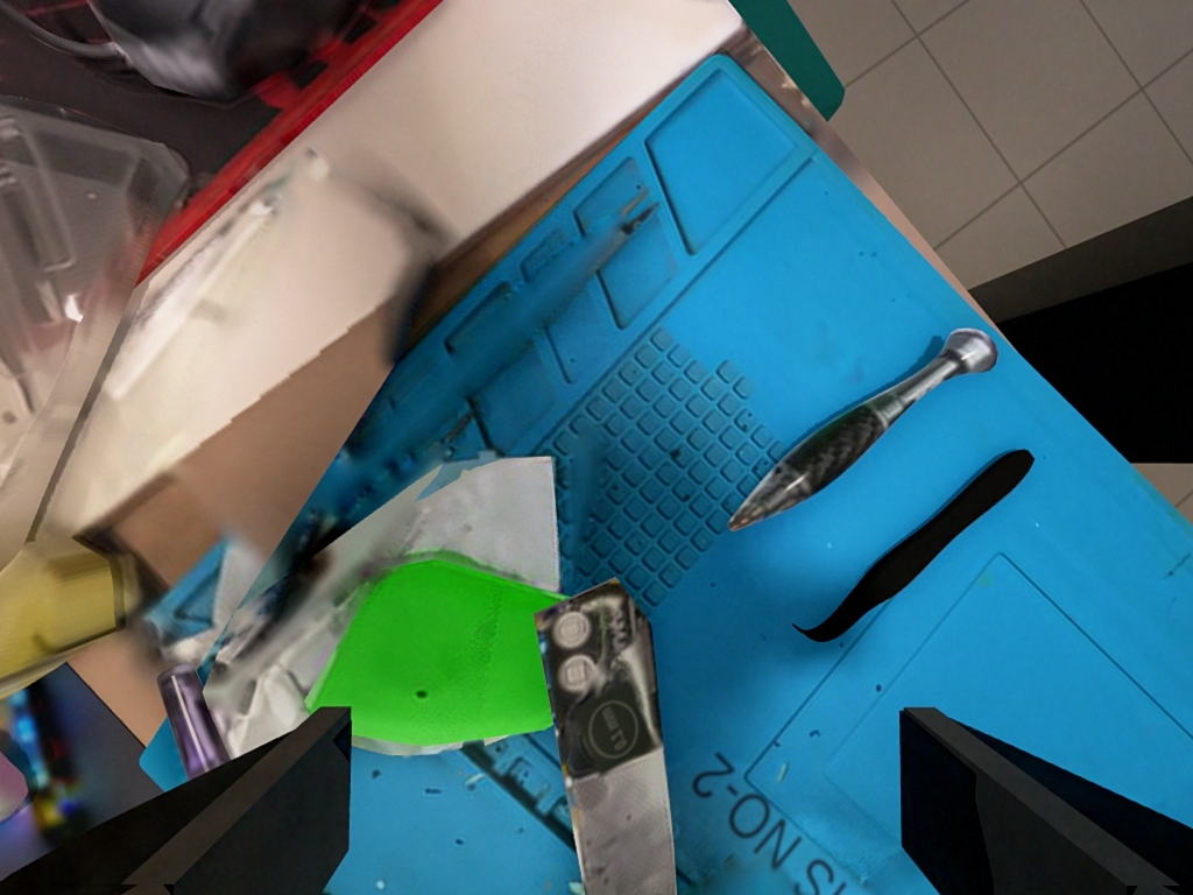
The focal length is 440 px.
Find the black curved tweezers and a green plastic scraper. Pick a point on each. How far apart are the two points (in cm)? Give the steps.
Black curved tweezers: at (937, 534), depth ≈ 15.1 cm
Green plastic scraper: at (397, 648), depth ≈ 13.2 cm
Difference across the image ≈ 17.8 cm
Depth difference = 15.1 - 13.2 = 1.9 cm
Distance = √(difference across the image² + depth difference²) = √(17.8² + 1.9²) = 17.9 cm
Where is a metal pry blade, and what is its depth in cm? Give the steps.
Pixel: (581, 633)
Edges: (558, 751), (662, 732)
Size in the image = √((662 - 558)² + (751 - 732)²) = 106 px
True size ≈ 3.4 cm
Distance = focal length · true size / size in the image = 440 · 3.4 / 106 = 14.1 cm
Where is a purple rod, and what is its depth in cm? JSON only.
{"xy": [185, 698], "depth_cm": 12.8}
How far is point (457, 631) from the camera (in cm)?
13.4
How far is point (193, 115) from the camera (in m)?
0.14
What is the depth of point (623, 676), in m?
0.14
